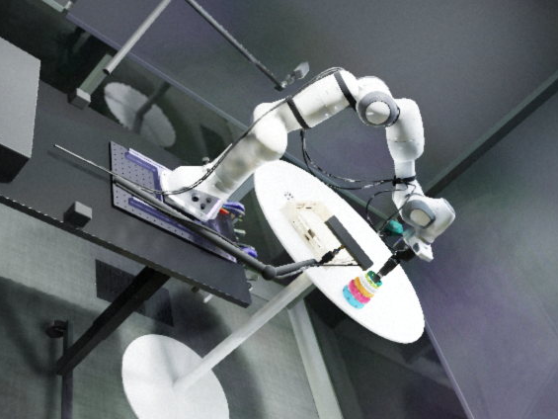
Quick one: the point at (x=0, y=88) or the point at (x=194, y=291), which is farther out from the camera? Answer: The point at (x=194, y=291) is the farther one.
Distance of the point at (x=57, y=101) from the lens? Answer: Around 2.02 meters.
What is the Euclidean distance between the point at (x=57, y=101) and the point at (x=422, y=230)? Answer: Close to 1.21 meters.
